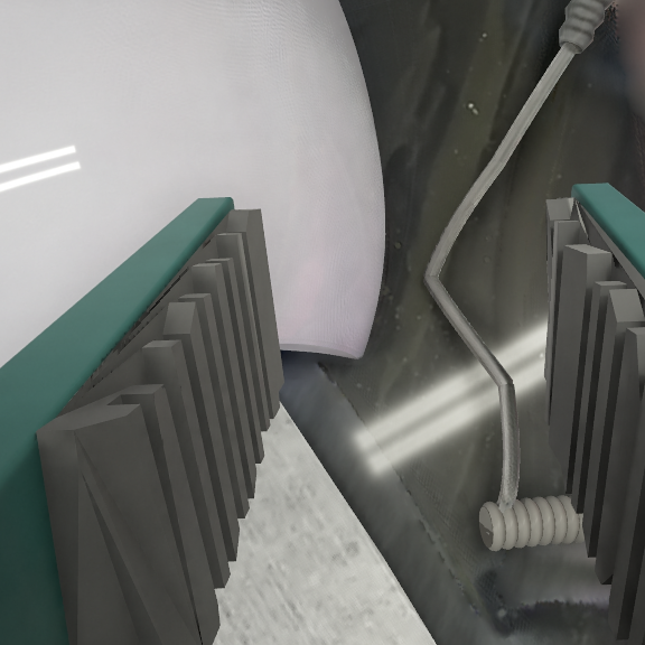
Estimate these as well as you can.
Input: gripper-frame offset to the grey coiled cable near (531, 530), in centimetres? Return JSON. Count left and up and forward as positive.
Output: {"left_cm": -2.8, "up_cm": -7.6, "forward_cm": 4.0}
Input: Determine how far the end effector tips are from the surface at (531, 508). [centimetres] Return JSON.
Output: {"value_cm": 8.9}
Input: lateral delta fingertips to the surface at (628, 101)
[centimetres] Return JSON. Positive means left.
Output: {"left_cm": -6.3}
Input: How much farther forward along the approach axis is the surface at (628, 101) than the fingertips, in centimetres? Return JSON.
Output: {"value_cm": 12.5}
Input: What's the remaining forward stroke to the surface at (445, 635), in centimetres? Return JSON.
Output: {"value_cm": 3.5}
